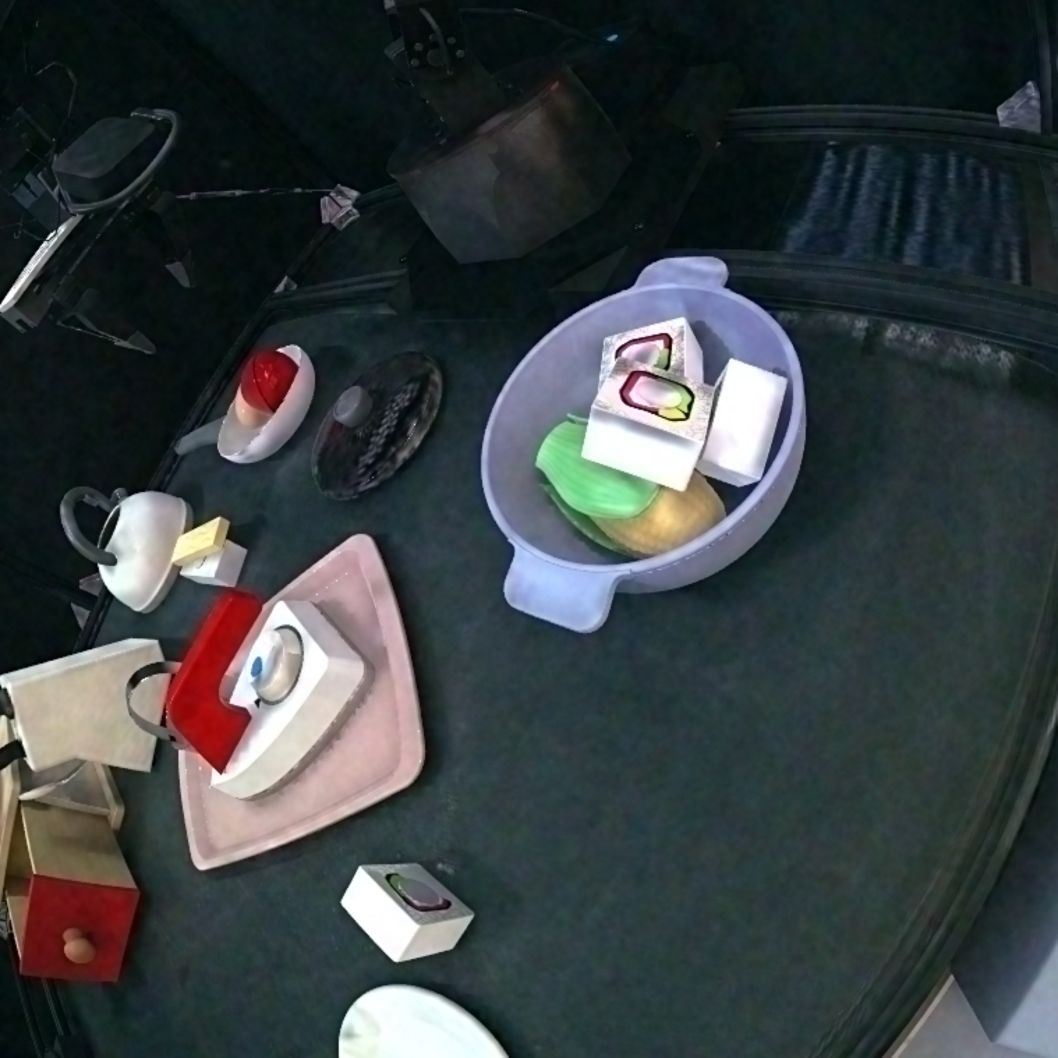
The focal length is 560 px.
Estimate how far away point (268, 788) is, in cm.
26.3
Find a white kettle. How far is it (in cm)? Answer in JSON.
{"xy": [155, 526], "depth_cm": 44.0}
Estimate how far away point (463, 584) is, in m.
0.26
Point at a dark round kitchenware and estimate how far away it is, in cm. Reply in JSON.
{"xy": [409, 402], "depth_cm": 33.2}
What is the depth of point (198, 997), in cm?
23.2
